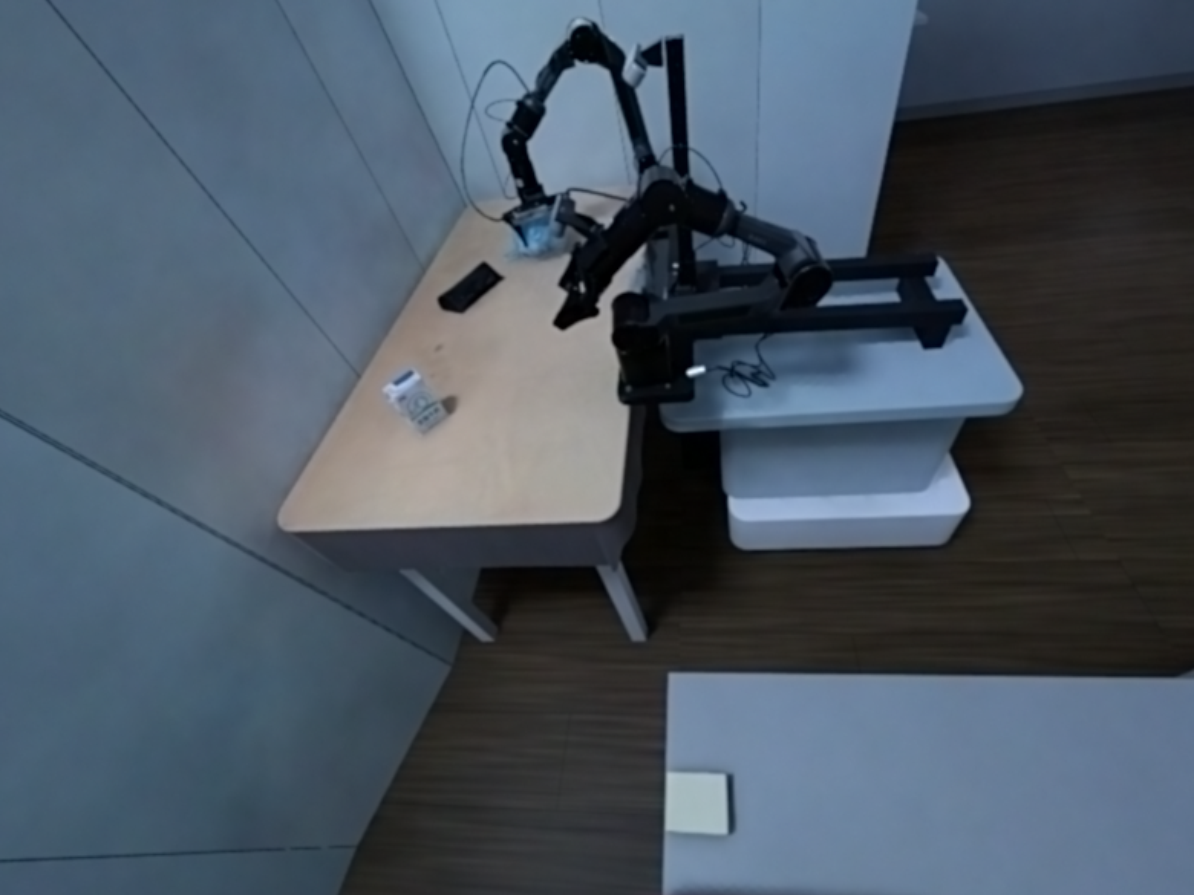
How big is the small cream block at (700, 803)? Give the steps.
Real span ≈ 6.3 cm
Endpoints: (665, 803), (726, 803)
Span in pixels = 726 − 665 = 61 px
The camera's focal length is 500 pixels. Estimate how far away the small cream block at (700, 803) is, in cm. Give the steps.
Distance from the camera = focal length × real span / span in pixels = 500 × 6.3 / 61 = 51.6 cm
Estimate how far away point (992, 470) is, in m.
1.582
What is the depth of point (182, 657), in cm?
75.1
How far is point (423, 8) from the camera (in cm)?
125.6
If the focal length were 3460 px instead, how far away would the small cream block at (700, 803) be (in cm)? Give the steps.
Distance from the camera = focal length × real span / span in pixels = 3460 × 6.3 / 61 = 357.3 cm
